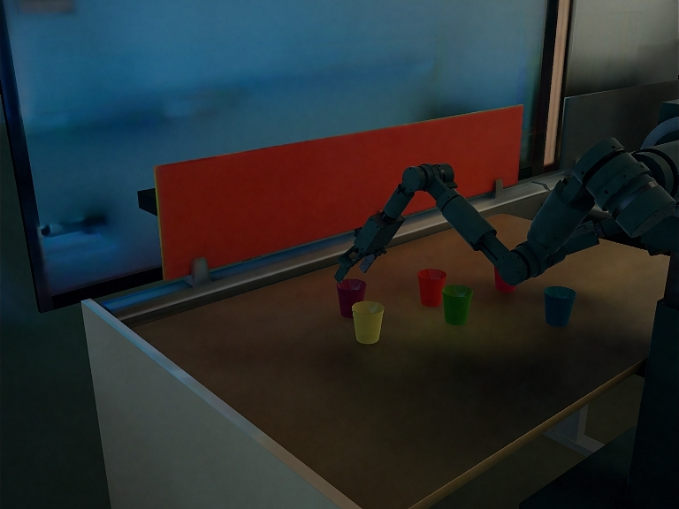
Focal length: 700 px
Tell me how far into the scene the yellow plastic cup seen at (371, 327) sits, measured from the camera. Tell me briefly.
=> About 1.63 metres from the camera.
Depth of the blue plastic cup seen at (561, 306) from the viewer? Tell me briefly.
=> I'd say 1.70 metres.
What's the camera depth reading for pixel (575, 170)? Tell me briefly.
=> 1.18 metres.
